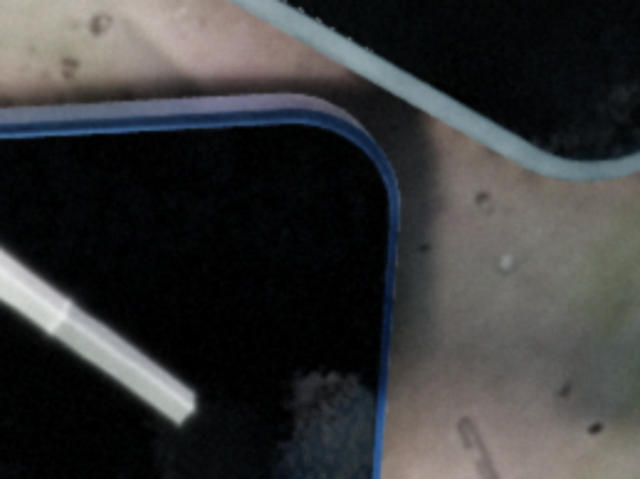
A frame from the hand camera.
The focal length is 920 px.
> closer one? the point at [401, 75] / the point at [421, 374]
point at [401, 75]
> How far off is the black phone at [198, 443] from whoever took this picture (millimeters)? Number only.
107
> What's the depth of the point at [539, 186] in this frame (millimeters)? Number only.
115
